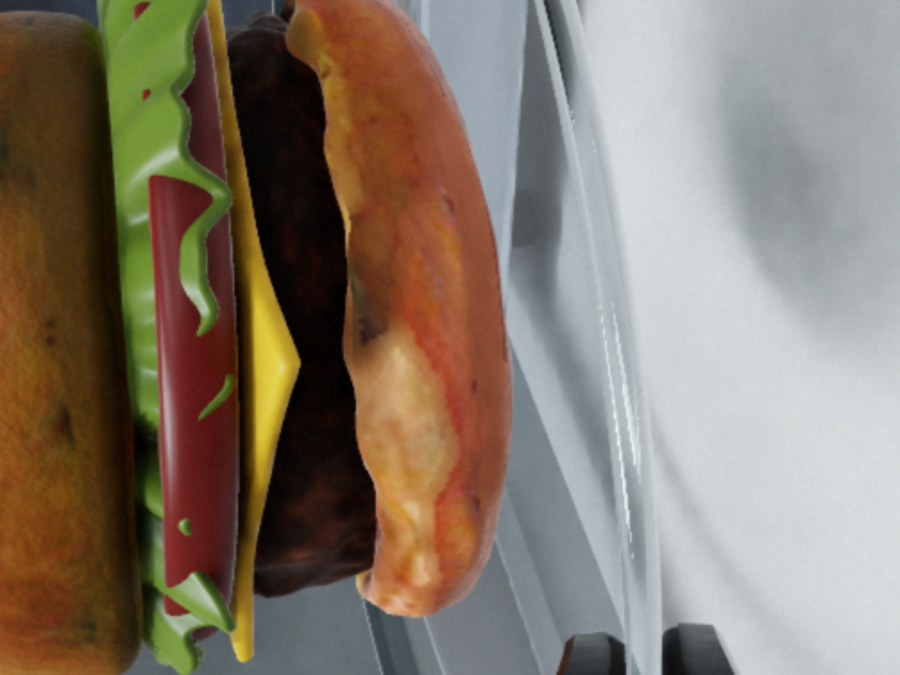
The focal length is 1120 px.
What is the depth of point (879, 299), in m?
0.227
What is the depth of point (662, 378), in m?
0.342
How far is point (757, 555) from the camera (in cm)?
30.0
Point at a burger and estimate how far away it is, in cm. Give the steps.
Position in the image: (271, 219)
Edge pixels: (88, 21), (172, 665)
Size in the image = √((172 − 88)² + (665 − 21)²) = 649 px
Actual size ≈ 9.0 cm
Depth = focal length × actual size ÷ size in the image = 1120 × 9.0 ÷ 649 = 15.5 cm
